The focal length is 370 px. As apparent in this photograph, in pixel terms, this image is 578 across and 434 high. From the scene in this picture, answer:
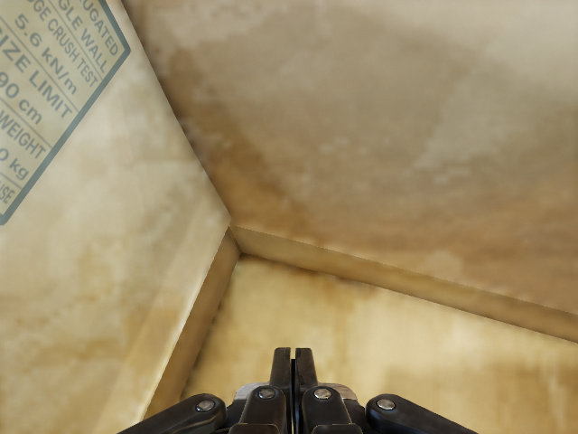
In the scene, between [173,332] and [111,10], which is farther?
[173,332]

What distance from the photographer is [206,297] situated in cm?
26.8

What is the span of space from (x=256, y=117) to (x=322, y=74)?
3.8cm

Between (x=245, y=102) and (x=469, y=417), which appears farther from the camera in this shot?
(x=469, y=417)

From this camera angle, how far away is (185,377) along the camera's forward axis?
10.49 inches

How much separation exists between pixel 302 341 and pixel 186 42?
223 mm

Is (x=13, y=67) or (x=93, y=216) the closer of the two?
(x=13, y=67)

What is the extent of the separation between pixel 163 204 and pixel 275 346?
16.0 centimetres

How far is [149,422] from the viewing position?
98mm

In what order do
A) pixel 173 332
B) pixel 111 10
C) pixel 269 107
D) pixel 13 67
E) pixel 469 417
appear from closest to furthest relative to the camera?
pixel 13 67
pixel 111 10
pixel 269 107
pixel 173 332
pixel 469 417

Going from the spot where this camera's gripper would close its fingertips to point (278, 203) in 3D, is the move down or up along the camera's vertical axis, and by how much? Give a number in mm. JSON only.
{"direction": "up", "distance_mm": 73}

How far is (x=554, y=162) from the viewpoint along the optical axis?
0.418 feet

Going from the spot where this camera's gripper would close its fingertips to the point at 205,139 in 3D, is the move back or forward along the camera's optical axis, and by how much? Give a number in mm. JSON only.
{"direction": "forward", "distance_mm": 19}

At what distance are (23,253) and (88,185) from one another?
0.029m

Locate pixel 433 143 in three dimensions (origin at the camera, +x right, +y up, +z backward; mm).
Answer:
(54, 28, -137)

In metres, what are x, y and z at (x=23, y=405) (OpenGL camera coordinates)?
(-0.085, -0.061, -0.118)

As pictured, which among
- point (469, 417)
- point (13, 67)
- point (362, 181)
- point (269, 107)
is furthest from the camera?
point (469, 417)

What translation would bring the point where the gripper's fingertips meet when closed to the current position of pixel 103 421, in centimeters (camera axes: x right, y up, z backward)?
(-8.2, -2.3, -0.3)

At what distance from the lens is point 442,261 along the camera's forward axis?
20.8 centimetres

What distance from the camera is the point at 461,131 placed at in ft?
0.423

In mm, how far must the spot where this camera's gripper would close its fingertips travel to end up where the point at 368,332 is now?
143

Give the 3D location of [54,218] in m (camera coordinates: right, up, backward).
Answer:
(-0.074, 0.000, -0.116)

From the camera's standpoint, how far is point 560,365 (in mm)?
269

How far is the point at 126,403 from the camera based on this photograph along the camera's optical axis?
0.566 ft

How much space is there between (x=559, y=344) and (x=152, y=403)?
292mm

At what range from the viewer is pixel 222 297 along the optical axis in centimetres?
30.0

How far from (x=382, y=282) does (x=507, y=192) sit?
0.515ft
